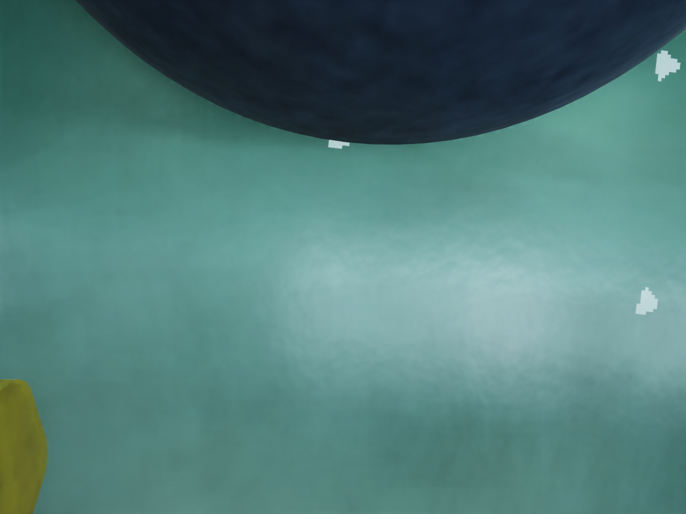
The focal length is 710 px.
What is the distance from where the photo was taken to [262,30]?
0.266ft

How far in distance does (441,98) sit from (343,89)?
1.3 cm

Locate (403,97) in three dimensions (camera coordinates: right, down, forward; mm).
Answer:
(8, -20, 90)

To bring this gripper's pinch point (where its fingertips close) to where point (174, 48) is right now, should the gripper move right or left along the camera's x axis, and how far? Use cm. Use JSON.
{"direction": "left", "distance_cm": 2.8}

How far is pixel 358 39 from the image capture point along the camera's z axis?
8.0 cm

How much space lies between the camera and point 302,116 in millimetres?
100

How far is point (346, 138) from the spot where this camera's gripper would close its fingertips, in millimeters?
43

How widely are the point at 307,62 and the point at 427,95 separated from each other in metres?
0.016

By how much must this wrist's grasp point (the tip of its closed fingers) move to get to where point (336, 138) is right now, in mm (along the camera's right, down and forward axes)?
(-7, -38, 23)

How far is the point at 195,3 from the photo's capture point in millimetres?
81

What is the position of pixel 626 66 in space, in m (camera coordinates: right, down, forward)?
(0.040, -0.027, 0.100)

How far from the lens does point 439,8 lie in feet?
0.247

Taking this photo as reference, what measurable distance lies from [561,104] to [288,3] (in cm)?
4.8

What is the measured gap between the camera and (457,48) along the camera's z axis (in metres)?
0.081

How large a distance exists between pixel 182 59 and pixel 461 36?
0.123 ft

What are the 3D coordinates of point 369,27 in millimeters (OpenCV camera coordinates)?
(3, -25, 78)

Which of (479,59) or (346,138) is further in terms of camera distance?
(346,138)

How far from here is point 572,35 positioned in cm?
8.3

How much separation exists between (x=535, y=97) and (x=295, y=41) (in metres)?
0.034

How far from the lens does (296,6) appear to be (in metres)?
0.077

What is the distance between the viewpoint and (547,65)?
0.087 m

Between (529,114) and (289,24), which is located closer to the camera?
(289,24)

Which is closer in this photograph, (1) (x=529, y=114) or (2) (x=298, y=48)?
(2) (x=298, y=48)
